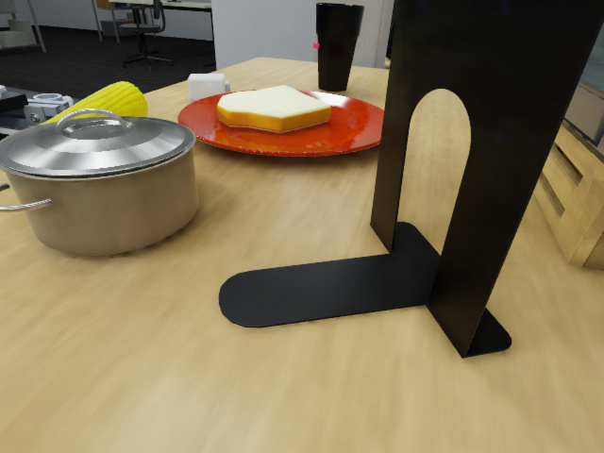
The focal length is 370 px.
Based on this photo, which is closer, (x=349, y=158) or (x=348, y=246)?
(x=348, y=246)

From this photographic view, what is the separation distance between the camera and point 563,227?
263 mm

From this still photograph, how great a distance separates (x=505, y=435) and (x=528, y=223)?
0.193 meters

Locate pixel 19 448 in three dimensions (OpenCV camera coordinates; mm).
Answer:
(-105, 83, 136)

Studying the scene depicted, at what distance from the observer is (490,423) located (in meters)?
0.152

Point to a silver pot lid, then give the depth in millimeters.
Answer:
(159, 139), 240 millimeters

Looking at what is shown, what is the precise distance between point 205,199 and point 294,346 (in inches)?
6.45

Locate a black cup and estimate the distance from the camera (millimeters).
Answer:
(341, 28), 573 millimeters

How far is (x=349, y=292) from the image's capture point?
8.32 inches

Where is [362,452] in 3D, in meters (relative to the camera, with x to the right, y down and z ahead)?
(0.023, 0.086, 0.140)

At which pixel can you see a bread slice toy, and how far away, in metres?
[286,108], 0.434 metres

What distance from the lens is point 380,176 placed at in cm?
24.4

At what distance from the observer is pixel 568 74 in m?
0.109

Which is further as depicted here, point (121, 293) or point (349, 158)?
point (349, 158)

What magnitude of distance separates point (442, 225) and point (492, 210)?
0.139 meters

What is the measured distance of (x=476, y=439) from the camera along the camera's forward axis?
14.6 cm

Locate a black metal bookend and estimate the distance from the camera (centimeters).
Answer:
(506, 107), 13.4 centimeters

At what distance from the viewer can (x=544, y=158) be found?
0.120 meters

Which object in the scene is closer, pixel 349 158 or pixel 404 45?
pixel 404 45

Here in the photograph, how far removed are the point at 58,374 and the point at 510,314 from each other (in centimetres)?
22.9

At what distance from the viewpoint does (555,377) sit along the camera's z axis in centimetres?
17.1
